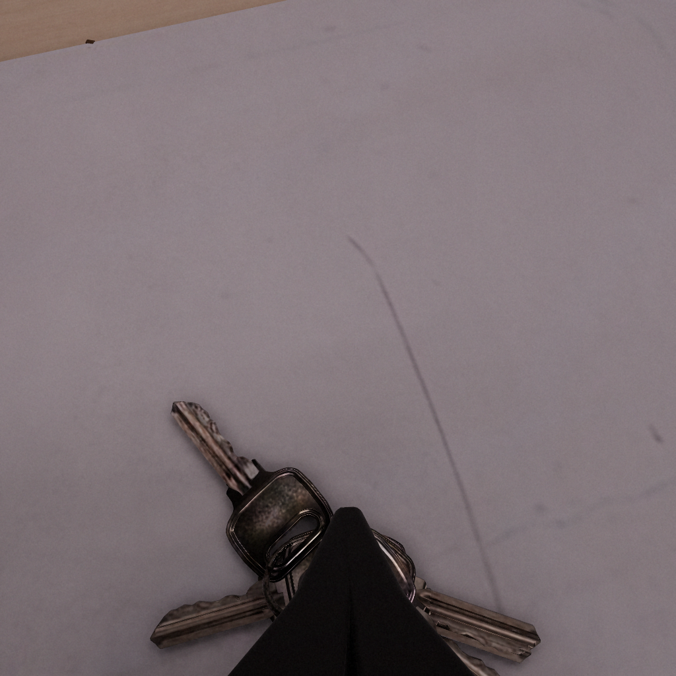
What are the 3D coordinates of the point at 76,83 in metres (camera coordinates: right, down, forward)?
(-0.094, -0.092, 0.185)

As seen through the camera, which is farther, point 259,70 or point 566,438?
point 259,70

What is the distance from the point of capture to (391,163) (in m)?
0.170

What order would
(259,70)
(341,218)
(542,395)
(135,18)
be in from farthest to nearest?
(135,18)
(259,70)
(341,218)
(542,395)

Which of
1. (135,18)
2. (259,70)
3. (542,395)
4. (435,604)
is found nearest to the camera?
(435,604)

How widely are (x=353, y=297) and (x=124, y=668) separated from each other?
109 mm

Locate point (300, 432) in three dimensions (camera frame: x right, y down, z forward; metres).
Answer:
(-0.010, 0.025, 0.138)

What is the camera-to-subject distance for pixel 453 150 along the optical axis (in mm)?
172

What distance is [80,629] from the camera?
12.1 cm

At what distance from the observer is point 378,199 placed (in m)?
0.165

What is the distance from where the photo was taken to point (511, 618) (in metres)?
0.119

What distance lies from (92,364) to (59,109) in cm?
9.9

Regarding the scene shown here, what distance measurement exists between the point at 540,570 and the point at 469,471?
28 mm

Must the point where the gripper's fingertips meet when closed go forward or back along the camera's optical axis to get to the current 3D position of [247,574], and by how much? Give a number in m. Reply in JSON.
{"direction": "forward", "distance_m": 0.019}

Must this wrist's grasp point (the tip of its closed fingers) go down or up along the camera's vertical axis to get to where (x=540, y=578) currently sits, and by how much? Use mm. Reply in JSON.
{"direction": "down", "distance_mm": 18}

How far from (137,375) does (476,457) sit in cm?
9.5

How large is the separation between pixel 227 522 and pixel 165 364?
47 millimetres

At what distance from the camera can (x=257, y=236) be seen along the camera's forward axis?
0.527ft

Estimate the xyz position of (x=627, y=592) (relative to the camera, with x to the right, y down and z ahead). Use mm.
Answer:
(69, 61, 123)

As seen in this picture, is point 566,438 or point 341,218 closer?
point 566,438

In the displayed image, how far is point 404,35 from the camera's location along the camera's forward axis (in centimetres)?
19.2

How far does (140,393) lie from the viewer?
0.467 feet

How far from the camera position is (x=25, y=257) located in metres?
0.159

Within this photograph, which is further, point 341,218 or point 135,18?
point 135,18

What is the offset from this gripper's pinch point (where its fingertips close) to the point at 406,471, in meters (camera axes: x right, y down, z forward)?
(0.016, -0.005, 0.028)

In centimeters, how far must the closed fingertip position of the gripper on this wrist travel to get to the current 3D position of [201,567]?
4.4

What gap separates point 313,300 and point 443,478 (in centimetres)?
6.2
